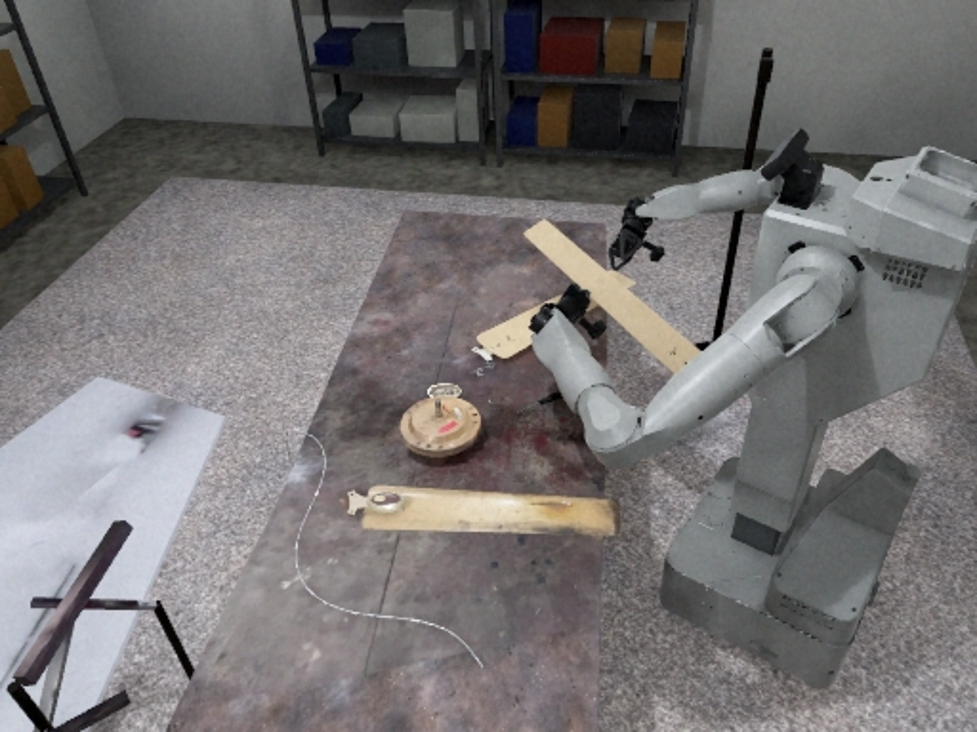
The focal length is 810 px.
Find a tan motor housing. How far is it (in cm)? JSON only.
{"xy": [451, 431], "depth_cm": 191.2}
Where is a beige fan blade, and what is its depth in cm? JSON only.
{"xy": [647, 321], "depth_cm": 210.8}
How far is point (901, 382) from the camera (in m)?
1.660
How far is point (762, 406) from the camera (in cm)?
190.2
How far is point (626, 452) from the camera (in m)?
1.534
